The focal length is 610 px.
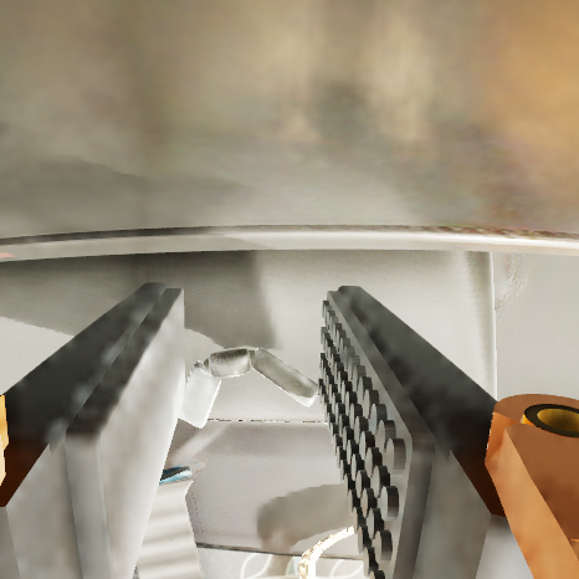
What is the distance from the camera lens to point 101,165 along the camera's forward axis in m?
0.087

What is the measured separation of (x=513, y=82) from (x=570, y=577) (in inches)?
2.35

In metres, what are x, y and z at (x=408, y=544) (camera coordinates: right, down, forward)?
(0.011, 0.022, 0.049)

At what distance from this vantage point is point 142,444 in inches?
2.57

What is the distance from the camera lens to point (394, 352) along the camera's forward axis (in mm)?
69

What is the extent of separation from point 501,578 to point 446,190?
7.6 cm

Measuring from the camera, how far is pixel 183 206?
0.347ft

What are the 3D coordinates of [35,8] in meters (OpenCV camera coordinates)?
(-0.023, -0.028, 0.051)

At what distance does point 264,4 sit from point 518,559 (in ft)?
0.169

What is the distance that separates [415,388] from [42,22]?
0.168ft

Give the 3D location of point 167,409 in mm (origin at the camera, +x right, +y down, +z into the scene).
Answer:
(-18, 17, 86)

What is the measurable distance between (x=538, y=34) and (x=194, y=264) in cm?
9.4

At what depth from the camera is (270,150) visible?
0.283ft

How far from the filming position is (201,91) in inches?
2.73

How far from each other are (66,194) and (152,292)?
0.022 m

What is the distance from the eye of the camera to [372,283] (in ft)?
0.449

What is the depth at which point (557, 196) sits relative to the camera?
0.102 m

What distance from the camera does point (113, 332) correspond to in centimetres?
7.3
